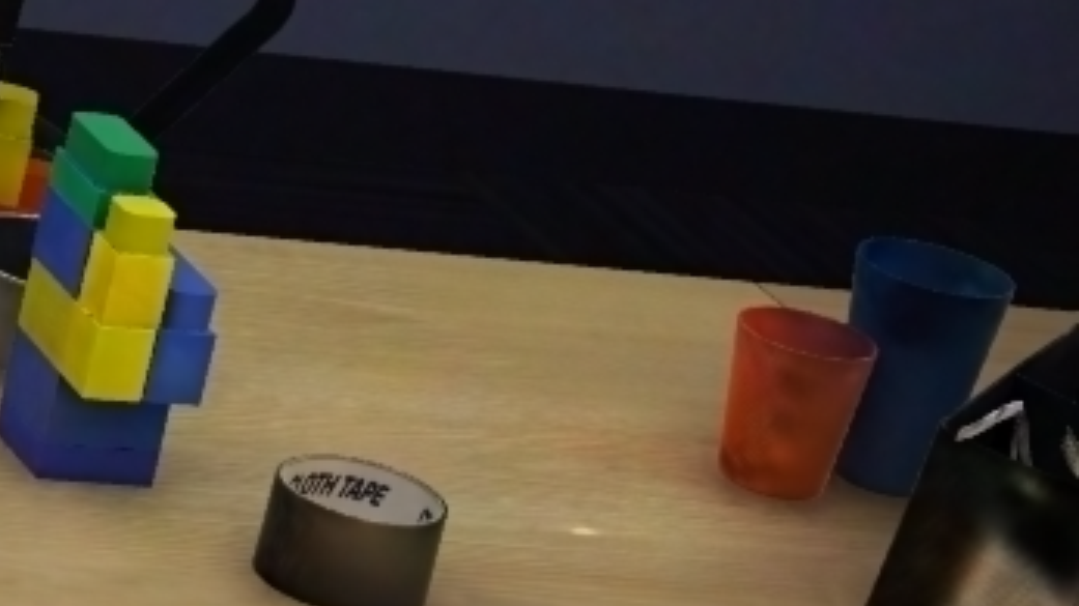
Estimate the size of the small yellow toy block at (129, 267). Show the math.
Actual size ≈ 6.4 cm
Endpoints: (116, 325), (146, 196)
Size in pixels = √((146 - 116)² + (325 - 196)²) = 132 px
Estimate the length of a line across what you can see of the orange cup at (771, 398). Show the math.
Actual size ≈ 6.6 cm
Endpoints: (728, 388), (851, 419)
Size in pixels = √((851 - 728)² + (419 - 388)²) = 127 px
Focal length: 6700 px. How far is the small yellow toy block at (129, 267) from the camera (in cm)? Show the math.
Distance = focal length × actual size / size in pixels = 6700 × 6.4 / 132 = 324.8 cm
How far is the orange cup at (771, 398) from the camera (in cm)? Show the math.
Distance = focal length × actual size / size in pixels = 6700 × 6.6 / 127 = 348.2 cm
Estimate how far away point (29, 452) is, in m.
3.302
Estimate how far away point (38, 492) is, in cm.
327.5
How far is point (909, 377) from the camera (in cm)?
352.0
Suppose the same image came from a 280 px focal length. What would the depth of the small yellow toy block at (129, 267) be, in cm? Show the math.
Distance = focal length × actual size / size in pixels = 280 × 6.4 / 132 = 13.6 cm
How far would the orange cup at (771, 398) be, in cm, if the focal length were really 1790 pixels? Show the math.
Distance = focal length × actual size / size in pixels = 1790 × 6.6 / 127 = 93.0 cm
